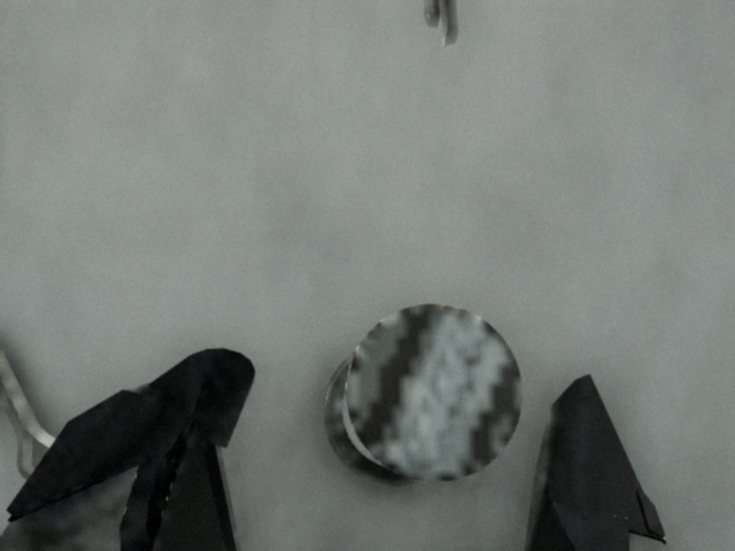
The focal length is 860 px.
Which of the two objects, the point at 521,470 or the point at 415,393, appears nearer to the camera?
the point at 415,393

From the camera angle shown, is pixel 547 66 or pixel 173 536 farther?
pixel 547 66

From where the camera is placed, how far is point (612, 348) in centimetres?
16.3

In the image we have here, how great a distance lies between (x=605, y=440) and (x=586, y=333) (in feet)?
0.155

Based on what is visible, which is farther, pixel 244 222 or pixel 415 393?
pixel 244 222

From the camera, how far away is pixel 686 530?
15.7 centimetres

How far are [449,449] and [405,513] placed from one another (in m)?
0.066

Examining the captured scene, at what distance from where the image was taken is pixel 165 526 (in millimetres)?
90

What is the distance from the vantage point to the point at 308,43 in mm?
173

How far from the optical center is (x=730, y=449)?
160 millimetres

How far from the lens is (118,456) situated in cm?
9.1

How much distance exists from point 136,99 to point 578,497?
0.368ft

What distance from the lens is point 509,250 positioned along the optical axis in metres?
0.166

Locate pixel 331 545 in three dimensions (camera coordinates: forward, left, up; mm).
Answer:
(154, 6, -48)

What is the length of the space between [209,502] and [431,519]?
0.060 meters

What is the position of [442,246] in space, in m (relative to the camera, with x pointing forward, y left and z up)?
(0.166, -0.014, 0.006)

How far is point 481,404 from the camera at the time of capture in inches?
3.77
